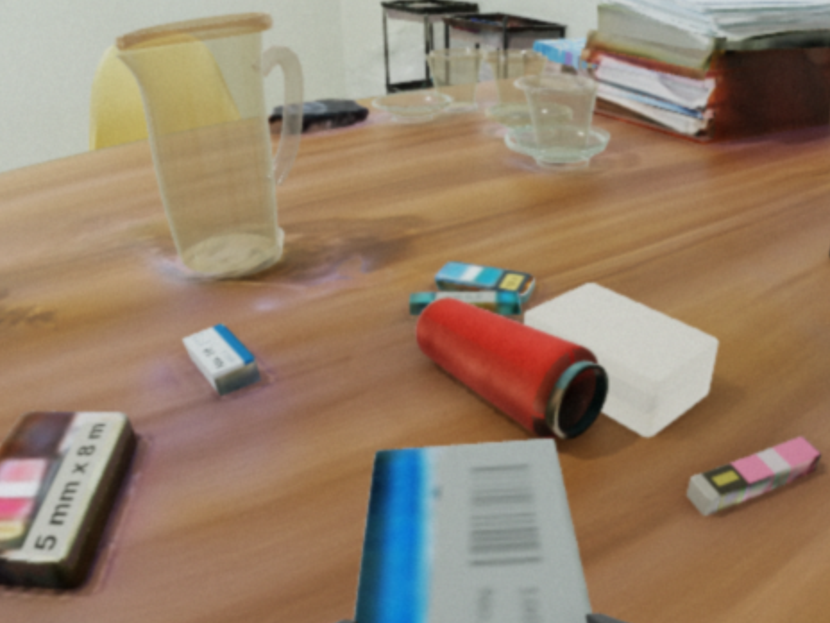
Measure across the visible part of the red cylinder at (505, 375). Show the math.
Actual span ≈ 4.5 cm
Edges: (494, 404), (525, 324)
Span in pixels = sqrt((525 - 494)^2 + (404 - 324)^2) = 86 px
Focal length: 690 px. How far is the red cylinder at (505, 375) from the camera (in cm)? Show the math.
Distance from the camera = focal length * actual span / span in pixels = 690 * 4.5 / 86 = 36.1 cm
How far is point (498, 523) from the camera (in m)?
0.116
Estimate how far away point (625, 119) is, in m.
0.950
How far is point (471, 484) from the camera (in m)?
0.127
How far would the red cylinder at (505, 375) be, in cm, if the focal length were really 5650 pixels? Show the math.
Distance from the camera = focal length * actual span / span in pixels = 5650 * 4.5 / 86 = 295.6 cm
